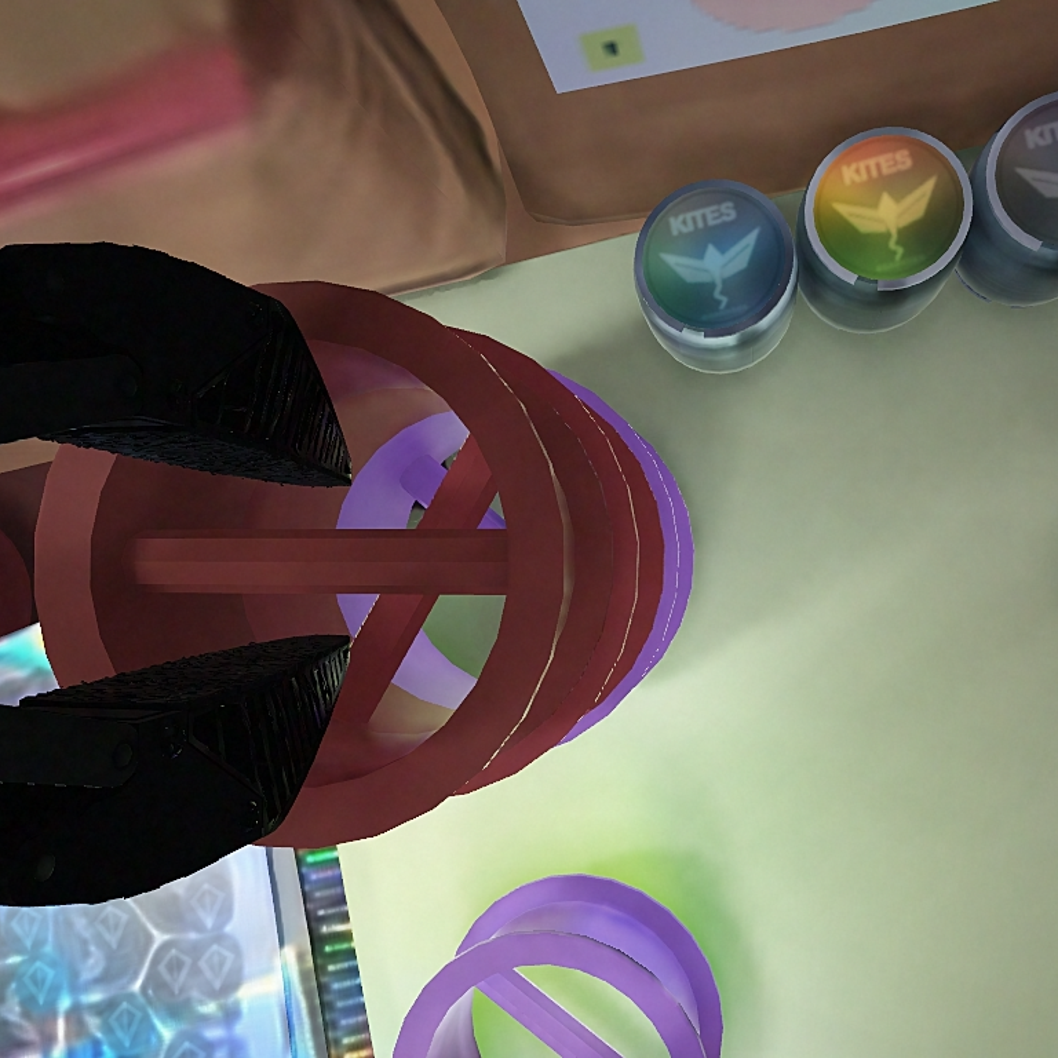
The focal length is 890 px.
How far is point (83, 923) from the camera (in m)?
0.41
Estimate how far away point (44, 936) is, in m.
0.41
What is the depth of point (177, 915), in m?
0.41
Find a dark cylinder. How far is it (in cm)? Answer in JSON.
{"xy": [860, 274], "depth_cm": 29.8}
